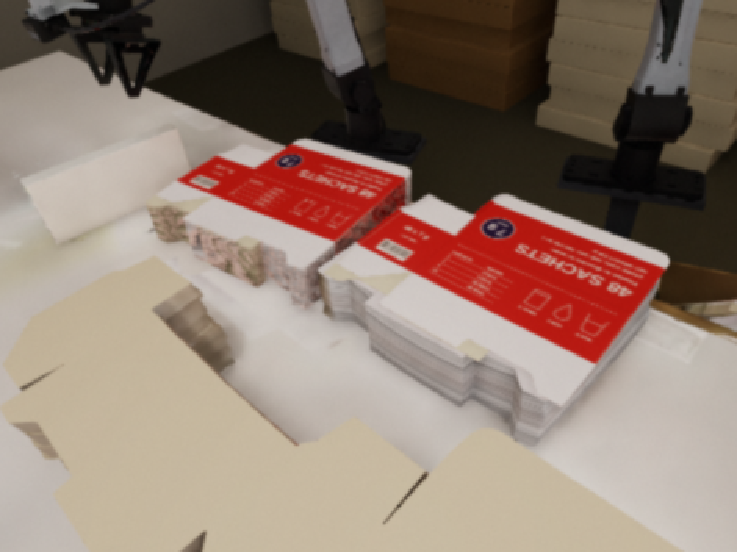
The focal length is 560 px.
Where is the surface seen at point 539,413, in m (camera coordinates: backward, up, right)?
(-0.526, -0.131, 0.162)

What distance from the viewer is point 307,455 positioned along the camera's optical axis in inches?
16.51

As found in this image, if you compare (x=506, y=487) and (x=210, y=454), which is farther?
(x=210, y=454)

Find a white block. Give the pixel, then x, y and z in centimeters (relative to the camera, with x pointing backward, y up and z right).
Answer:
[135,164], at (-90.2, 18.0, -37.7)

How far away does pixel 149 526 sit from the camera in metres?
0.388

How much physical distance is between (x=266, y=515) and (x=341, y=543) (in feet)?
0.189

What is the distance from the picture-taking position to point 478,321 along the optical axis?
1.925 feet

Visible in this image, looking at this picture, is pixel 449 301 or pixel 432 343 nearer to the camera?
pixel 432 343

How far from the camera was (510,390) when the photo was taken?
56.0 cm

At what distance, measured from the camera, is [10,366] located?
0.512 m

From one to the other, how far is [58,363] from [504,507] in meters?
0.408

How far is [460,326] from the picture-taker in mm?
584

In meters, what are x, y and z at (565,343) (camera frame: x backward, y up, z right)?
(-0.555, -0.067, 0.197)

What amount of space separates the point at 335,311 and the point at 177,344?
8.93 inches

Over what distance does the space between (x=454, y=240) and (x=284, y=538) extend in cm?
42.1

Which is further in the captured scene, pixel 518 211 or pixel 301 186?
pixel 301 186

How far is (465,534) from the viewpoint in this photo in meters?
0.367

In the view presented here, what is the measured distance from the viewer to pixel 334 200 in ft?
2.591
